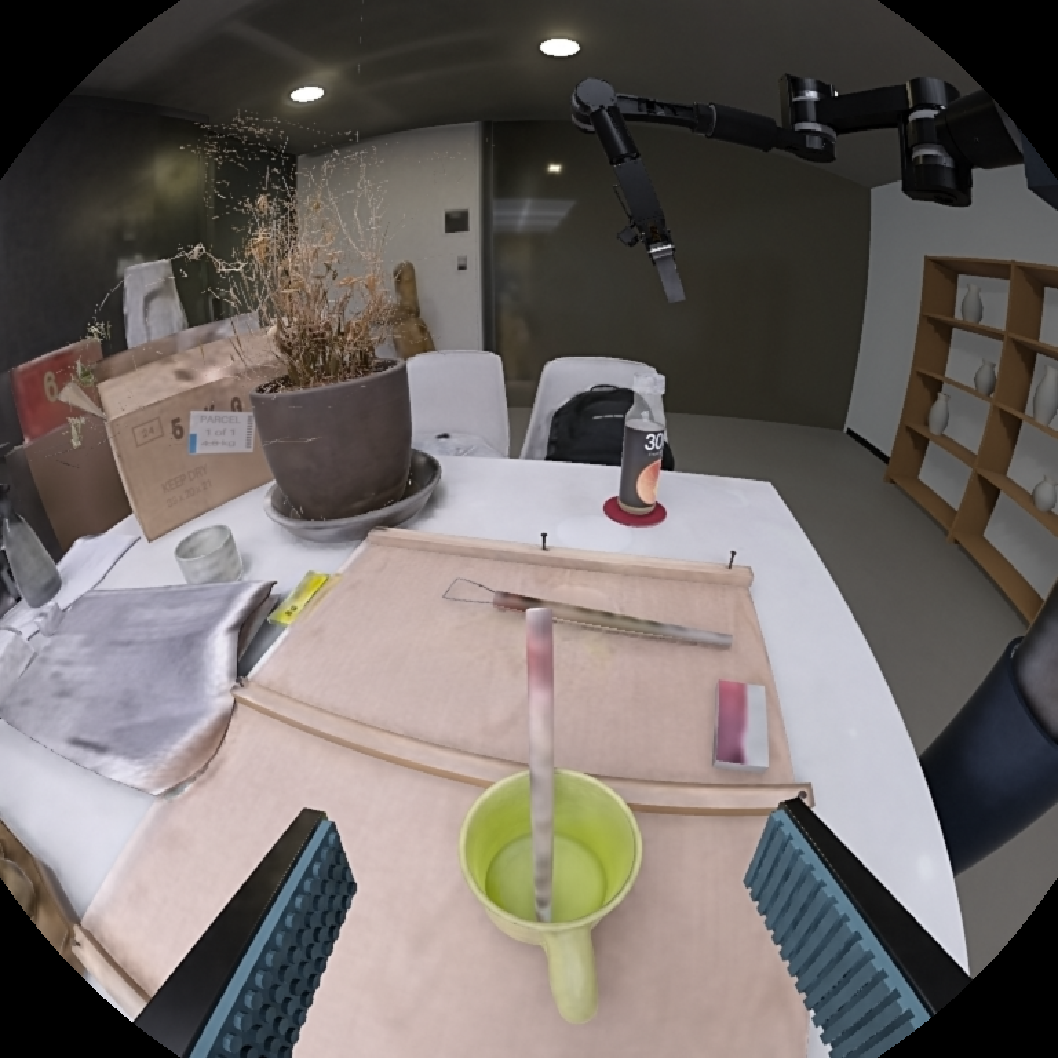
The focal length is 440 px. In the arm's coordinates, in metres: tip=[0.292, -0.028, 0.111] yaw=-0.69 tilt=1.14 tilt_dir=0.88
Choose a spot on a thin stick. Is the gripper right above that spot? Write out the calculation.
Thin stick: pixel (537, 696)
Going straight down, the gripper lands at: (540, 927)
Offset right in the image ≈ -0.002 m
Offset up in the image ≈ 0.079 m
Image right, in the arm's axes = (cos(yaw), sin(yaw)) = (cos(-0.69), sin(-0.69)) = (0.771, -0.637)
Image up, in the arm's axes = (-sin(yaw), cos(yaw)) = (0.637, 0.771)
Move = offset right × image right + offset up × image up = -0.002 × (0.771, -0.637) + 0.079 × (0.637, 0.771) = (0.049, 0.062) m
New position = tip + move = (0.292, -0.028) + (0.049, 0.062) = (0.341, 0.034) m
Distance to move = √(0.049² + 0.062²) = 0.079 m
Lined up (within 0.02 m)? 0.079 ≥ 0.02, so no
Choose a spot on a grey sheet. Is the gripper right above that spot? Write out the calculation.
Grey sheet: pixel (164, 670)
Going straight down, the gripper lands at: (540, 927)
Offset right in the image ≈ -0.363 m
Offset up in the image ≈ 0.162 m
Image right, in the arm's axes = (cos(yaw), sin(yaw)) = (cos(-0.69), sin(-0.69)) = (0.771, -0.637)
Image up, in the arm's axes = (-sin(yaw), cos(yaw)) = (0.637, 0.771)
Move = offset right × image right + offset up × image up = -0.363 × (0.771, -0.637) + 0.162 × (0.637, 0.771) = (-0.177, 0.356) m
New position = tip + move = (0.292, -0.028) + (-0.177, 0.356) = (0.115, 0.328) m
Distance to move = √((-0.177)² + 0.356²) = 0.398 m
Lined up (within 0.02 m)? 0.398 ≥ 0.02, so no
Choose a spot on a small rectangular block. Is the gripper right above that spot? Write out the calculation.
Small rectangular block: pixel (739, 723)
Going straight down, the gripper lands at: (540, 927)
Offset right in the image ≈ 0.155 m
Offset up in the image ≈ 0.134 m
Image right, in the arm's axes = (cos(yaw), sin(yaw)) = (cos(-0.69), sin(-0.69)) = (0.771, -0.637)
Image up, in the arm's axes = (-sin(yaw), cos(yaw)) = (0.637, 0.771)
Move = offset right × image right + offset up × image up = 0.155 × (0.771, -0.637) + 0.134 × (0.637, 0.771) = (0.205, 0.005) m
New position = tip + move = (0.292, -0.028) + (0.205, 0.005) = (0.497, -0.023) m
Distance to move = √(0.205² + 0.005²) = 0.205 m
Lined up (within 0.02 m)? 0.205 ≥ 0.02, so no
